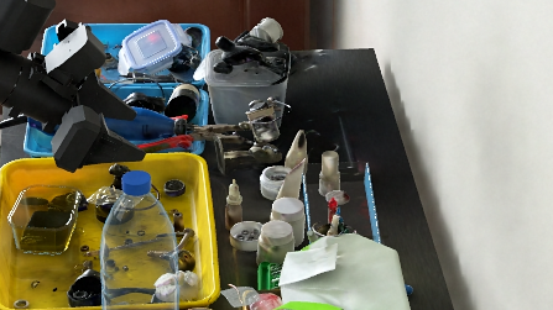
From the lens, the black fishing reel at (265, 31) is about 290 centimetres away.
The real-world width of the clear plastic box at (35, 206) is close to 9 centimetres.
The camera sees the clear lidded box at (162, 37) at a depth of 303 centimetres.
